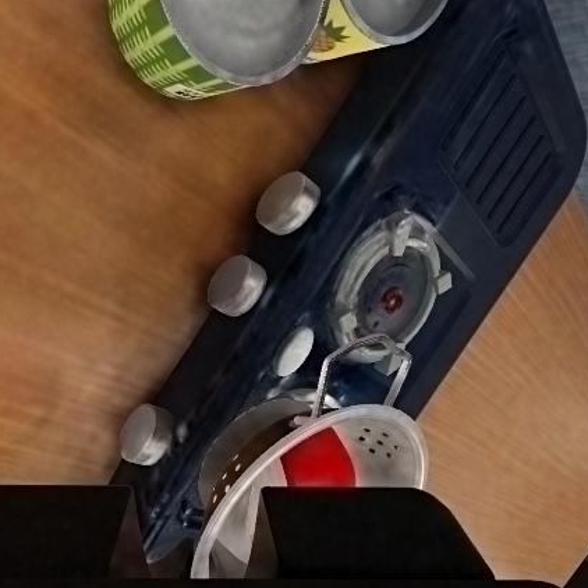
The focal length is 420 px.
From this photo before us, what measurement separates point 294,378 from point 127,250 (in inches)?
4.20

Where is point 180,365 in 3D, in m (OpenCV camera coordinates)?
(-0.064, 0.039, 0.215)

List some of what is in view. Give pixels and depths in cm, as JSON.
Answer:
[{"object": "silver metal colander", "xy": [279, 429], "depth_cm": 13.2}]

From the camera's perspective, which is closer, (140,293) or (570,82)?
(140,293)

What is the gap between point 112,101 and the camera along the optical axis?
0.162m

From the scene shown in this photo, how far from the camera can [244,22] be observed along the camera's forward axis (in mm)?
144

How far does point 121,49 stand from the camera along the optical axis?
6.21 inches

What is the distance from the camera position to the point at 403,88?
20.8cm

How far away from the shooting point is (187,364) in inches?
8.35

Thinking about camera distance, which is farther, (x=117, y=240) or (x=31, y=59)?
(x=117, y=240)

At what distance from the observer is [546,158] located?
0.937 feet

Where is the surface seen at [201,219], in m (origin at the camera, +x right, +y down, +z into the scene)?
(-0.049, -0.037, 0.203)

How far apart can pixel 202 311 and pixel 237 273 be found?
0.039 m

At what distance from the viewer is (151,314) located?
201mm

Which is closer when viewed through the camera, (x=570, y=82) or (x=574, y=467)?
(x=570, y=82)

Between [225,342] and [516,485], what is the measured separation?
52.4cm

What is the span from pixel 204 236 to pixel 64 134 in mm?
78

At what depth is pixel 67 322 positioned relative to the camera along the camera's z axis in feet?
0.576
